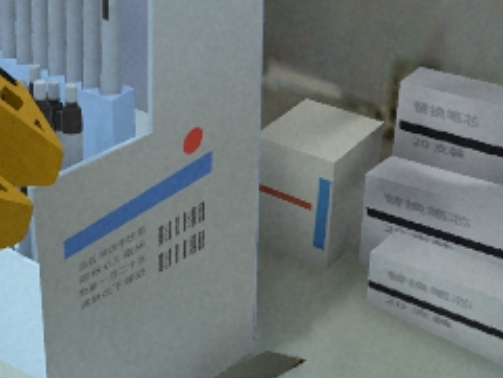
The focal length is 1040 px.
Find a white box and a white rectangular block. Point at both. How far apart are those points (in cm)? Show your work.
White box: pixel (458, 205), depth ≈ 67.4 cm
White rectangular block: pixel (445, 120), depth ≈ 70.3 cm
Difference in the image plane ≈ 5.6 cm
Depth difference = 70.3 - 67.4 = 2.9 cm
Total distance = sqrt(difference in the image plane^2 + depth difference^2) = sqrt(5.6^2 + 2.9^2) = 6.3 cm
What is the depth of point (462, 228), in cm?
67.9
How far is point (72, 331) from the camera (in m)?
0.544
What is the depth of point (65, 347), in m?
0.545
